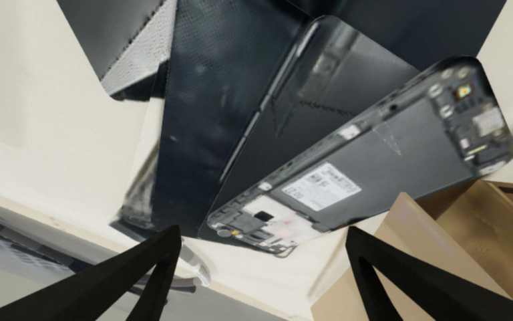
Say whether the spot at (248, 148) is less than 2.8 centimetres from the pincer tips. (Y/N) N
Where is the spot at (128, 203) left-right relative to the gripper fingers, and how far? Reply in plain English. The side-to-side move that centers the gripper on the spot at (128, 203) is 9.5 centimetres left.
Test item: indicate whether the spot at (188, 259) is located left or right of the gripper. Reply in plain English. The spot at (188, 259) lies to the gripper's left.
would 3 centimetres of forward travel leave the gripper short of the spot at (188, 259)
(Y/N) Y
How far ahead of the fingertips, along the gripper's axis, is the spot at (128, 203)? Reply in plain English. The remaining forward travel before the fingers are even with the spot at (128, 203) is 3.6 centimetres.
how far is the spot at (188, 259) off the gripper line vertically in the hand cam
Reply in plain English. The up/down offset of the spot at (188, 259) from the tool axis, in the gripper's frame, is 8.1 centimetres down.
